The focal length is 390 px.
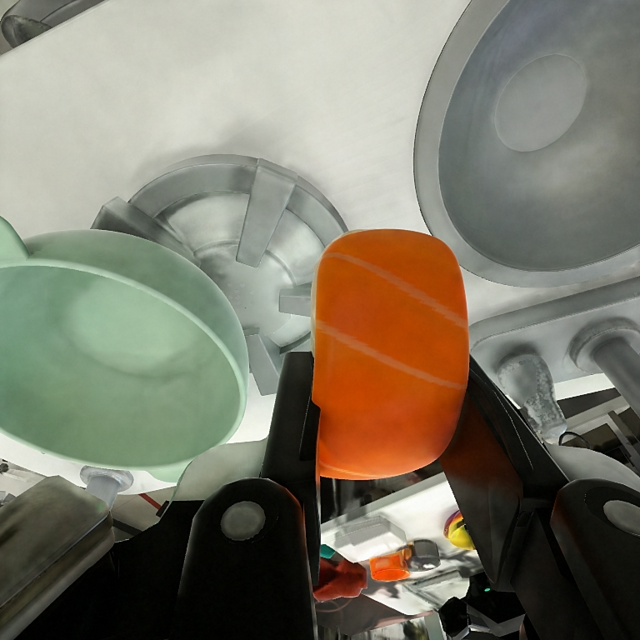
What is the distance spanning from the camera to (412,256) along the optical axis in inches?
2.49

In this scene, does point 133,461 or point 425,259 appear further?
point 133,461

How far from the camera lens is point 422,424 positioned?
66mm

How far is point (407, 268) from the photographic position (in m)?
0.06

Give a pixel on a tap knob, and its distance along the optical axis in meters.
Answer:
[517, 372], 0.224 meters

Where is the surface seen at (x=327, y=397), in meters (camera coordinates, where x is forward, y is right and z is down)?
(0.062, 0.001, 0.012)

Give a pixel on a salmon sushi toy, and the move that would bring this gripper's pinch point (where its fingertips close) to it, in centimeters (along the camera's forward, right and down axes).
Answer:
(360, 337), offset (-2.7, -0.6, -1.2)

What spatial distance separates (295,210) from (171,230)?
2.43 inches

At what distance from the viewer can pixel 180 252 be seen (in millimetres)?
186

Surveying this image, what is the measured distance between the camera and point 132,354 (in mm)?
209

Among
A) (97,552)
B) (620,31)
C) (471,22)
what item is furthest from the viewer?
(620,31)

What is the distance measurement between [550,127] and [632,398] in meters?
0.16

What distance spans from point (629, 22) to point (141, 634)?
0.936 ft

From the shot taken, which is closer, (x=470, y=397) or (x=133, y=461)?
(x=470, y=397)

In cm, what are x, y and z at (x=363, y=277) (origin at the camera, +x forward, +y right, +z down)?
(6.1, 0.7, -0.7)

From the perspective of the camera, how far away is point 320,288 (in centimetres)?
6.3

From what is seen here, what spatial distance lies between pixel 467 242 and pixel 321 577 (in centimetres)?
100.2

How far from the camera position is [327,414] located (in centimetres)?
6.3

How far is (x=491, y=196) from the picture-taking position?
9.39 inches
